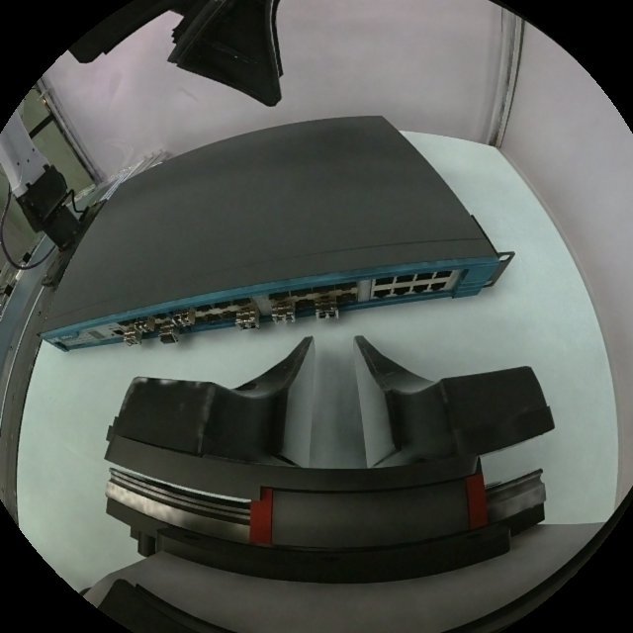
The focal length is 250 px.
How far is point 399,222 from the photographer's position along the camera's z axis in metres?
0.158

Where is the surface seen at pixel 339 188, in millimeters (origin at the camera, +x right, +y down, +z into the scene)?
(19, -103, 183)

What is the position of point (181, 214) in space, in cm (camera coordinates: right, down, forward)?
(-12.6, -9.6, 19.8)

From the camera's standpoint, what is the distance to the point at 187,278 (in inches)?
6.16

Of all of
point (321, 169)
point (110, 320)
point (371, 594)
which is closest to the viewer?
point (371, 594)

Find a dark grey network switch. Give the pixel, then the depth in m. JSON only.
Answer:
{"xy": [278, 226], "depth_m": 0.168}

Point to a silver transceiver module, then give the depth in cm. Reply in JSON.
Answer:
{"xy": [326, 306], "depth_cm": 15.9}

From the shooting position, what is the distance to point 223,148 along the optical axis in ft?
0.873

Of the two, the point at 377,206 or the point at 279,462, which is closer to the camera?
the point at 279,462

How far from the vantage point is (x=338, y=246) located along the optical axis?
15.2cm

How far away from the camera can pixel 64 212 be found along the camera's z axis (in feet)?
0.800

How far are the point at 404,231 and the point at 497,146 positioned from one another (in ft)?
1.495

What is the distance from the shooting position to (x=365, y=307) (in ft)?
0.577

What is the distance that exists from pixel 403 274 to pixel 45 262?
2.371 feet

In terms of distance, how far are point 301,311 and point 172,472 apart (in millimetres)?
153

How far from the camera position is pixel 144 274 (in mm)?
166

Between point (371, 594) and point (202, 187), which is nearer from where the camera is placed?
point (371, 594)

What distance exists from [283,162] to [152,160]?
1.554ft

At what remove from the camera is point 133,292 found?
0.160 meters
